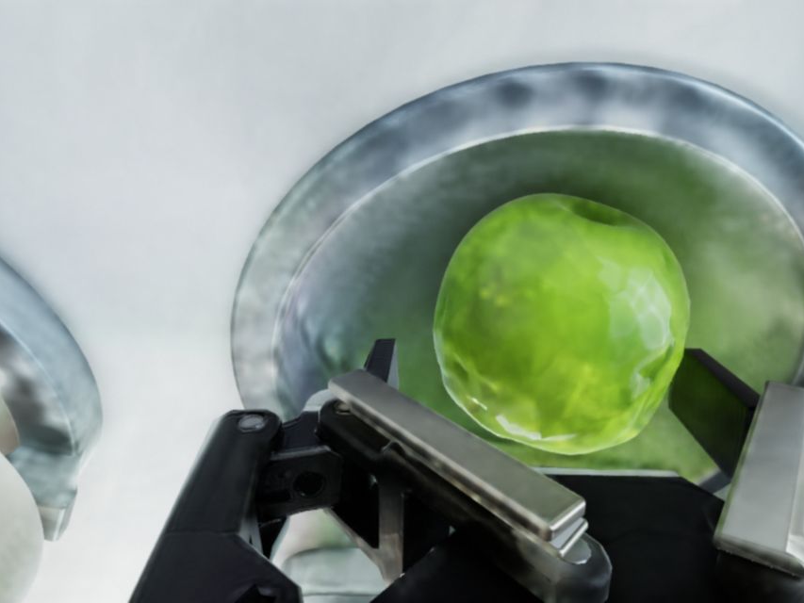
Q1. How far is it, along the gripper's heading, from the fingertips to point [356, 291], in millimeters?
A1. 9 mm ahead.

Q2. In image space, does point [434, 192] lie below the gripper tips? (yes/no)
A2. No.

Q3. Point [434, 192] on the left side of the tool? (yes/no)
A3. Yes

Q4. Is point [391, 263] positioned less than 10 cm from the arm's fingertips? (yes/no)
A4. Yes

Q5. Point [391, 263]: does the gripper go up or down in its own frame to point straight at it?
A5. To aim directly at point [391, 263], the end effector must shift, in its own frame, up.

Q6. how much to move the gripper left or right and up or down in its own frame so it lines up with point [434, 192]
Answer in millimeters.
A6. Move the gripper 31 mm left and 48 mm up.

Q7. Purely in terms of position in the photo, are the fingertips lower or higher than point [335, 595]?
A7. In the photo, the fingertips appear higher than point [335, 595].

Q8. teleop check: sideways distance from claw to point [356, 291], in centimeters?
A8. Probably 5.8 cm left.

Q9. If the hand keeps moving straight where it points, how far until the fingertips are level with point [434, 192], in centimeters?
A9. Point [434, 192] is 1.1 cm ahead.

